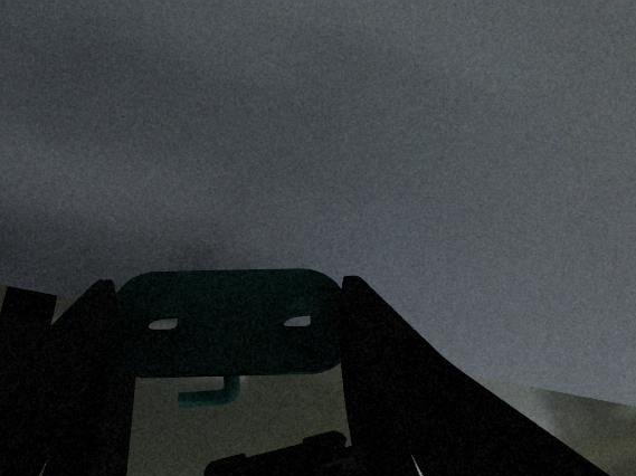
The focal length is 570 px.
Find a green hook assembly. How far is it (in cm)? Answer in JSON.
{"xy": [227, 322], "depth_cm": 10.9}
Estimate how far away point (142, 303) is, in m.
0.11
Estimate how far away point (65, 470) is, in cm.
9.4
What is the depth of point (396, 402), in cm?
7.9
